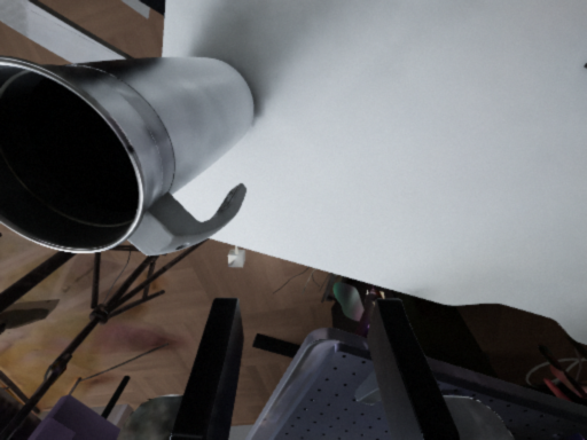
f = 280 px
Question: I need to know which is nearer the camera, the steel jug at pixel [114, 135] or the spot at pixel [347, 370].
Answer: The steel jug at pixel [114, 135]

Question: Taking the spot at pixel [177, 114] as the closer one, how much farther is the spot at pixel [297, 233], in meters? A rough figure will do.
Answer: Approximately 0.24 meters

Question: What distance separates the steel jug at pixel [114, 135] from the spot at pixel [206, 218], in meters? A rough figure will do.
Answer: Approximately 0.19 meters

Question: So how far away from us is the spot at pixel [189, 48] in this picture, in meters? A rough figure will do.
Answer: Approximately 0.29 meters

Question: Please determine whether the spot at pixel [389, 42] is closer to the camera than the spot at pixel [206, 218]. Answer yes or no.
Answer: Yes

